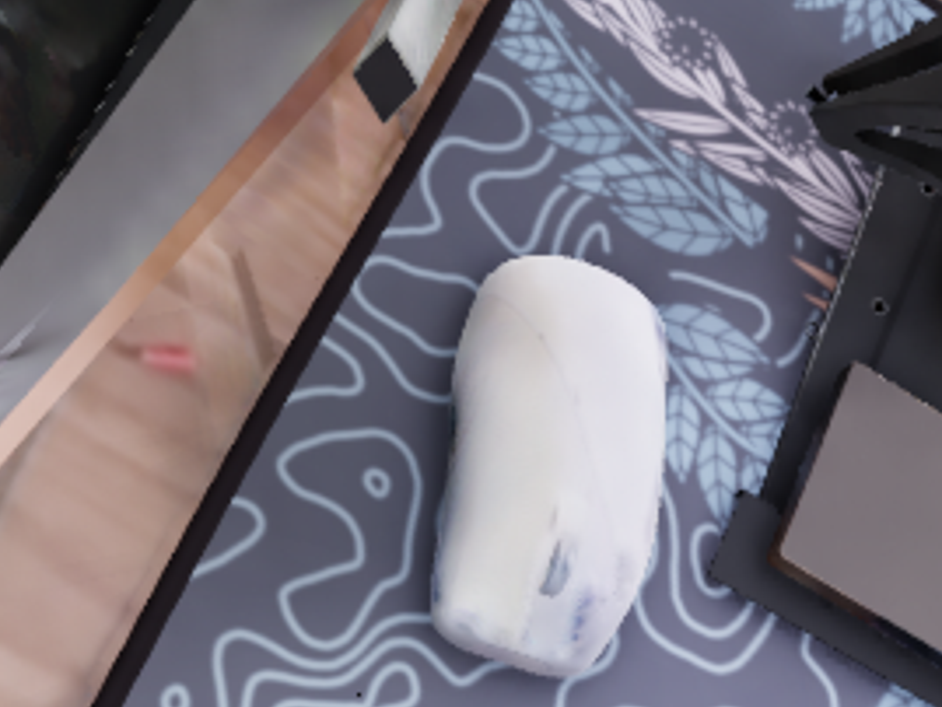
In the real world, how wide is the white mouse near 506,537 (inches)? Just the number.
2
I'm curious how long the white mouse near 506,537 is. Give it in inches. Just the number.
5
